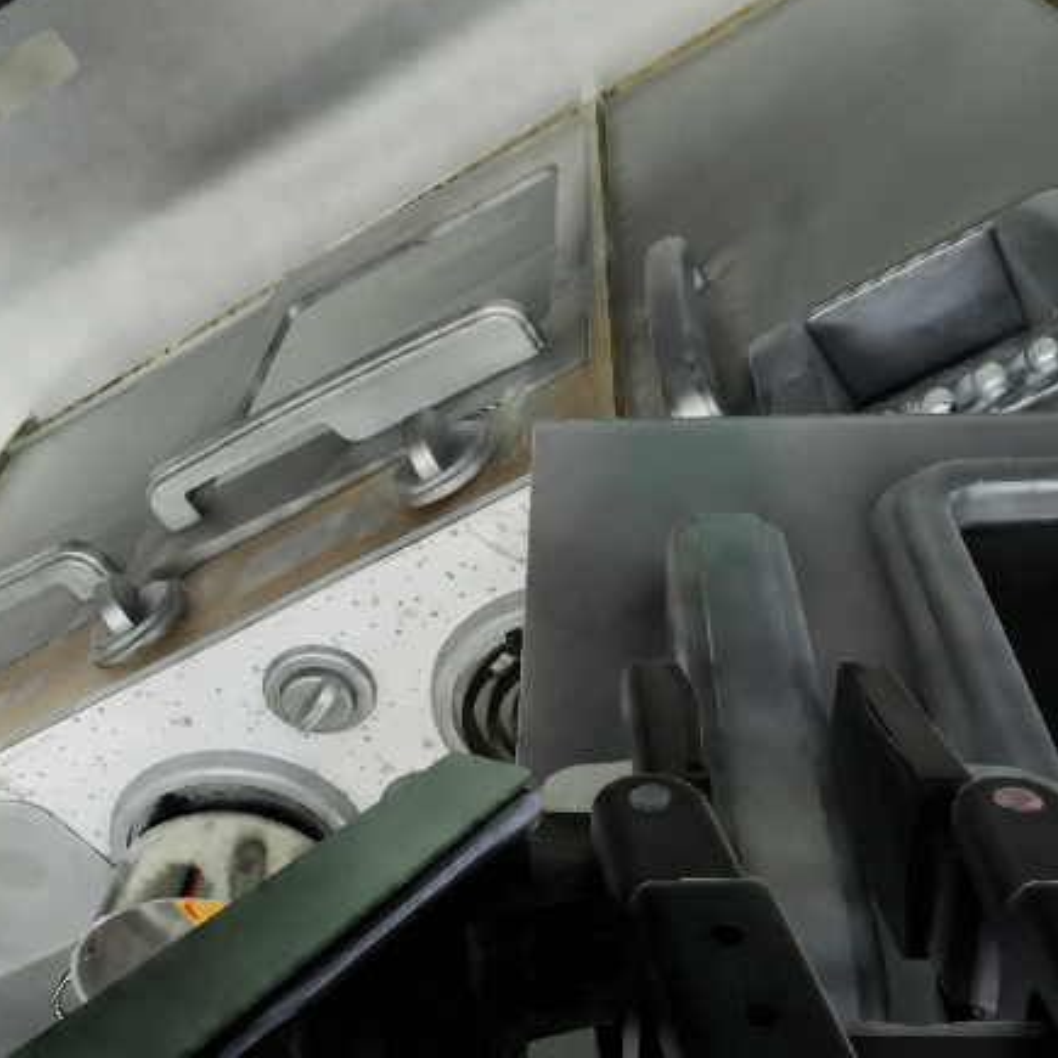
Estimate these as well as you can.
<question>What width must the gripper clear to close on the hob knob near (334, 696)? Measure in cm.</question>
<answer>3.6 cm</answer>
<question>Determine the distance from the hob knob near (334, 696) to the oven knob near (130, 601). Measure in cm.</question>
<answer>13.6 cm</answer>
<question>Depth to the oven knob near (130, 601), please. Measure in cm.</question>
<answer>62.5 cm</answer>
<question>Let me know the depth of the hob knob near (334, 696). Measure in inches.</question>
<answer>22.2 in</answer>
